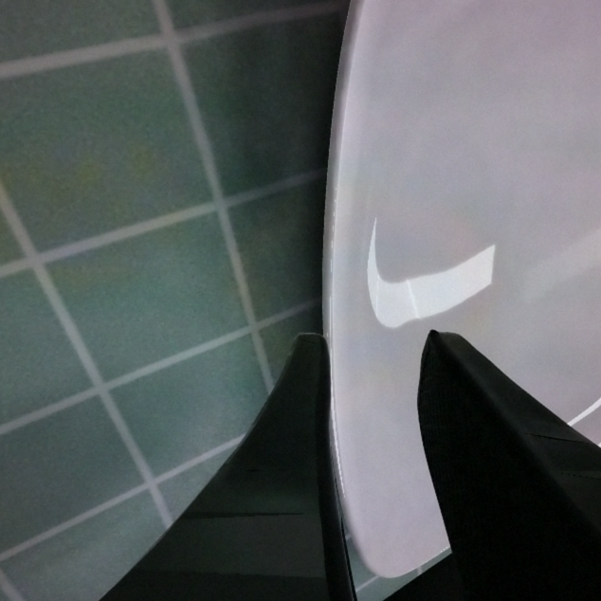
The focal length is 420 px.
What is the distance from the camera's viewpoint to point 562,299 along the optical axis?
183 millimetres

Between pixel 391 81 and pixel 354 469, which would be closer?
pixel 391 81

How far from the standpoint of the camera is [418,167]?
0.428ft

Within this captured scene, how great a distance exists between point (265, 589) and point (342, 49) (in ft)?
0.317

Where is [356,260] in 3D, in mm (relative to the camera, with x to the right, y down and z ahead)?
(17, -12, 131)

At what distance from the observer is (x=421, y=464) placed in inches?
7.05

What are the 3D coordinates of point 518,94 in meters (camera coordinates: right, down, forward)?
(0.070, -0.067, 0.136)

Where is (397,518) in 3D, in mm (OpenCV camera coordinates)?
(39, 87, 170)

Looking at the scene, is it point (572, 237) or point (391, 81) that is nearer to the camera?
point (391, 81)

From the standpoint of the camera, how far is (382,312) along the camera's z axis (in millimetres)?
144

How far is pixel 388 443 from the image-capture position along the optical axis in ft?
0.543

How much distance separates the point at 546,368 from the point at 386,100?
0.150 m

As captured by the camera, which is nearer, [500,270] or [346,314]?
[346,314]

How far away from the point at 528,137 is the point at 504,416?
0.405 ft

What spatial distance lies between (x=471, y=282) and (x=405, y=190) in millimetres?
48

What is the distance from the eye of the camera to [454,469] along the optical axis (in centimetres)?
7.2

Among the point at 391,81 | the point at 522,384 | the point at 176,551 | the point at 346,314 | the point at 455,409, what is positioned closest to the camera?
the point at 176,551

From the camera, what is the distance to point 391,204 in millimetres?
131

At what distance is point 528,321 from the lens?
179 mm

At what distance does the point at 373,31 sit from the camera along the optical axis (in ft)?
0.324

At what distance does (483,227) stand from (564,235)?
45 mm

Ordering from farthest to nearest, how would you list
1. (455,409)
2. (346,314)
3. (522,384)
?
(522,384), (346,314), (455,409)

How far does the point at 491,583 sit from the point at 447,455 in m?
0.020
